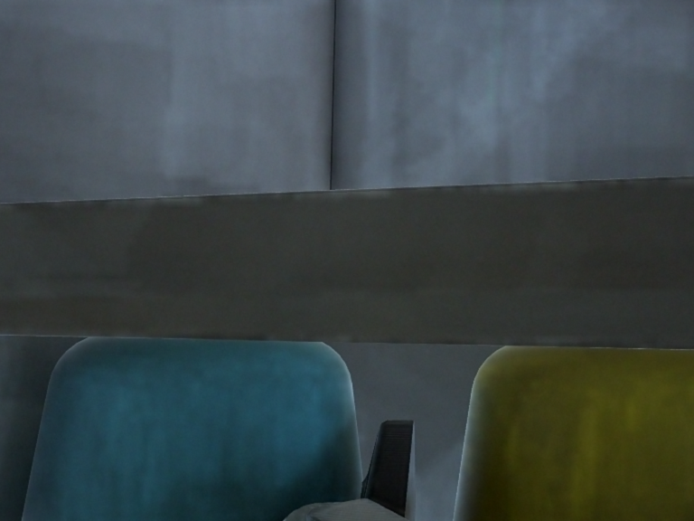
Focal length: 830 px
Which is more close to camera, the spot at pixel (347, 488) or the spot at pixel (118, 141)?
Answer: the spot at pixel (347, 488)
farther from camera: the spot at pixel (657, 317) or the spot at pixel (84, 453)?
Answer: the spot at pixel (84, 453)
Estimate, in the real 3D scene, the distance from the spot at pixel (84, 453) to the spot at pixel (4, 379). In mm, please.
Answer: roughly 40 millimeters
The spot at pixel (4, 379) is further than the spot at pixel (266, 385) by how much? In mm, please.
Answer: roughly 28 millimeters
